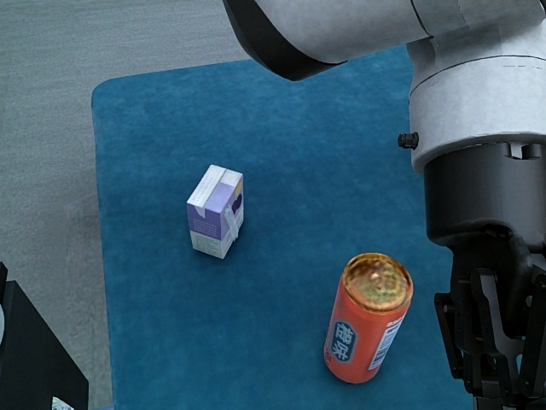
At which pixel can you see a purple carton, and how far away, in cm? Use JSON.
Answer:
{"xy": [210, 236], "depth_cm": 51.6}

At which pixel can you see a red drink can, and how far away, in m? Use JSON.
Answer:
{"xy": [363, 280], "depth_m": 0.367}

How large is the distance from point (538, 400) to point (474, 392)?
2.15 inches

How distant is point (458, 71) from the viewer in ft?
0.881

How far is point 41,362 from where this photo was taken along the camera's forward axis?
55.8 centimetres

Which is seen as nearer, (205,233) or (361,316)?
(361,316)

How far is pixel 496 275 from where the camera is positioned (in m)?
0.253

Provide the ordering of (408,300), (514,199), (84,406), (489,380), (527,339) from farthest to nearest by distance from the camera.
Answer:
(84,406) > (408,300) > (489,380) > (514,199) > (527,339)

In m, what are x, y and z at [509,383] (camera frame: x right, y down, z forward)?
(0.117, 0.088, 0.234)

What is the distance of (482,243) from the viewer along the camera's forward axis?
10.55 inches

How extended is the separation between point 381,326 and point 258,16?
242 millimetres

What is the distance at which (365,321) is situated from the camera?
35.7 cm

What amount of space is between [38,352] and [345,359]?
0.380 metres

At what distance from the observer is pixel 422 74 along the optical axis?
0.291m

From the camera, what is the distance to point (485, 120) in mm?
254

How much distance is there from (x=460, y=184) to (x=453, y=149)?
2.4 centimetres

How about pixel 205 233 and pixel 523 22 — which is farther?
pixel 205 233

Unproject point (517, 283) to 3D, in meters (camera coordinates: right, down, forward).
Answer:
(0.122, 0.039, 0.236)

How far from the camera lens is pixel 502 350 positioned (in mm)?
239
